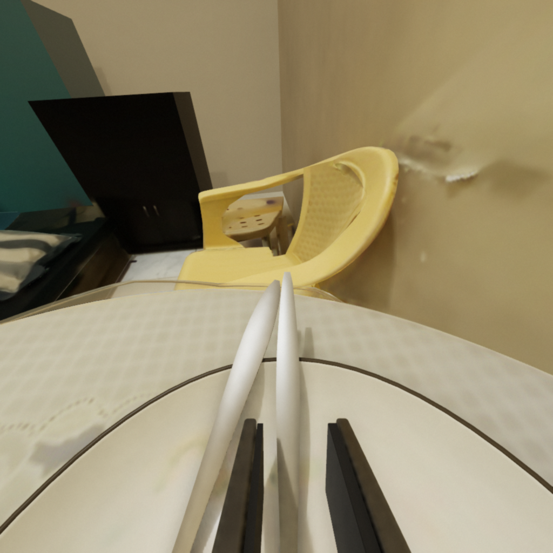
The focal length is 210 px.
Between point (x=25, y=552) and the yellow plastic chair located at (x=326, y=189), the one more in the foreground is point (x=25, y=552).
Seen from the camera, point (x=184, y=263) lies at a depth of 0.773 m.
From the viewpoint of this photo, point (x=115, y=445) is 0.086 m away.
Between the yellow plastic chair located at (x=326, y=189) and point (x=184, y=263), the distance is 0.543 m.
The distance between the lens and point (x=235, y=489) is 0.053 m.
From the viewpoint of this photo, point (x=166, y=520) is 0.084 m away.
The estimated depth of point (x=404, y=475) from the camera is 0.088 m.
